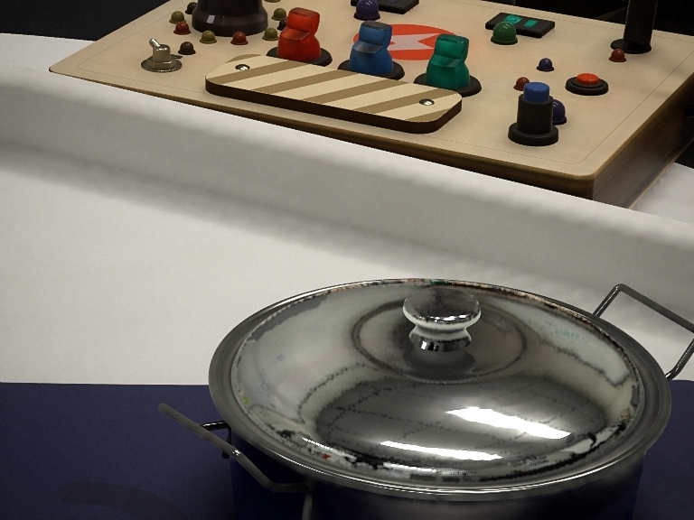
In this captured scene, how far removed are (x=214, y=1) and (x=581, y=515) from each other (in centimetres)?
37.5

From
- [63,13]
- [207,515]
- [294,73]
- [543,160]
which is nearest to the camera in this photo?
[207,515]

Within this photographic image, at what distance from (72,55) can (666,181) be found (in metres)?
0.207

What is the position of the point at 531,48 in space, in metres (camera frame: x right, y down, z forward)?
(0.065, -0.075, 0.792)

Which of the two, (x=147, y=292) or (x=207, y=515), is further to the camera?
(x=147, y=292)

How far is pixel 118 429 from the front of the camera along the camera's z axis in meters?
0.533

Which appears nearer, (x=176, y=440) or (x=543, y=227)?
(x=176, y=440)

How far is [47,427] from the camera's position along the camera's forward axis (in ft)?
1.745

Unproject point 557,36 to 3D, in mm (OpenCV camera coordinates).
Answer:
(75, -80, 804)

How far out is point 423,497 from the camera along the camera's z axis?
439 millimetres

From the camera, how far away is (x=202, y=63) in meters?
0.765

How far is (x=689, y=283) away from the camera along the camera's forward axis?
638 millimetres

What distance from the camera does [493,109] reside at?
2.407ft

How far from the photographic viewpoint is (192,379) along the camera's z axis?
60.5 cm

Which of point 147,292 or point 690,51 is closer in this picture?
point 147,292

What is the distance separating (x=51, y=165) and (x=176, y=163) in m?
0.048

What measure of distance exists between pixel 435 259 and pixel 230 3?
16.1cm

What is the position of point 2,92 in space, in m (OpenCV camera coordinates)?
(-0.114, -0.055, 0.740)

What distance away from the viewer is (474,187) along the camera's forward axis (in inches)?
26.24

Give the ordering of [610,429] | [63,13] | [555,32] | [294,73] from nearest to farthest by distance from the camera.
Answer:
[610,429] → [294,73] → [555,32] → [63,13]

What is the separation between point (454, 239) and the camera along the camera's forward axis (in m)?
0.671

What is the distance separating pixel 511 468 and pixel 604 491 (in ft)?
0.082
